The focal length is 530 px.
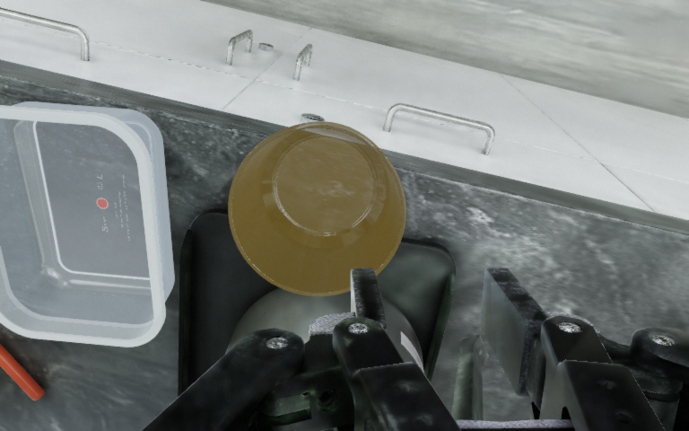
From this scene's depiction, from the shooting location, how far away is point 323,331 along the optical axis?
0.429 ft

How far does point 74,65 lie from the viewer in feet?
1.592

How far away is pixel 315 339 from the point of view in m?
0.127

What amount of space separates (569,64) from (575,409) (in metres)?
1.242

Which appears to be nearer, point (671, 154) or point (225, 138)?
point (225, 138)

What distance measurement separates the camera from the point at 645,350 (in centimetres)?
11.6

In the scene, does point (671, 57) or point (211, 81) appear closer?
point (211, 81)

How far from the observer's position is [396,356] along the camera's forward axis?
11.0 centimetres

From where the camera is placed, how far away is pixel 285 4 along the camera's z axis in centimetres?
116.6

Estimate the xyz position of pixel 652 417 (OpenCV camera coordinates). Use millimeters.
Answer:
(50, 33, 86)

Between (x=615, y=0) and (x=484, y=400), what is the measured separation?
99.4 cm

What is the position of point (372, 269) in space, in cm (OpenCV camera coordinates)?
(0.9, 1.6, 16.2)

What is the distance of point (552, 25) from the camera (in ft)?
3.784

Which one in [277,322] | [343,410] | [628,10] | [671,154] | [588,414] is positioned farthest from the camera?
[628,10]

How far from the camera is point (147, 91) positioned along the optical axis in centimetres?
46.7

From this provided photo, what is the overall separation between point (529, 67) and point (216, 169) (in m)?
0.981

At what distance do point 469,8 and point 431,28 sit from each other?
0.288 ft
